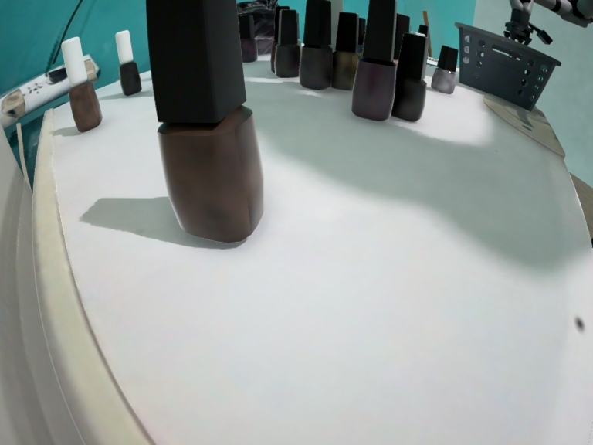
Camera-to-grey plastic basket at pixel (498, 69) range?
30.5 cm or so.
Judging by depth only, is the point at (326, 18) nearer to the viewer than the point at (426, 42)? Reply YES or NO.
NO.
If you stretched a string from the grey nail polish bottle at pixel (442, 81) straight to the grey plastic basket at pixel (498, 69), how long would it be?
Roughly 17.8 cm.
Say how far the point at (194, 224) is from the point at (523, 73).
Somewhere around 50.7 cm.
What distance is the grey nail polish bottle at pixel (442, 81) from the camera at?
Approximately 26.5 cm.
